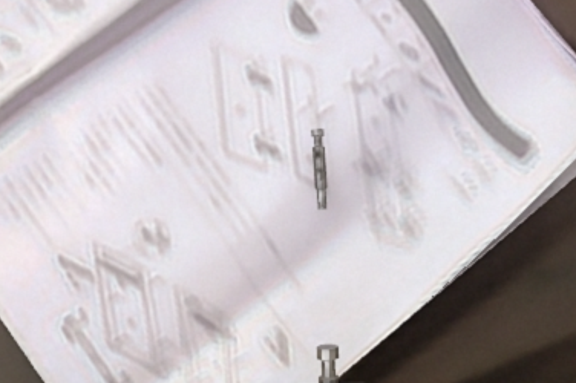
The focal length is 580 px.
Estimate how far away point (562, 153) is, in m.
0.281
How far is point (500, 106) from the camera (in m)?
0.282
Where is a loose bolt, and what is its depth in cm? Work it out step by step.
Position in the image: (320, 158)
Opposite edges: (317, 128), (322, 209)
Size in pixels = sqrt((322 - 317)^2 + (209 - 128)^2) = 81 px
Actual size ≈ 3.8 cm
Distance = focal length * actual size / size in pixels = 580 * 3.8 / 81 = 27.2 cm
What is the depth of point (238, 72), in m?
0.279
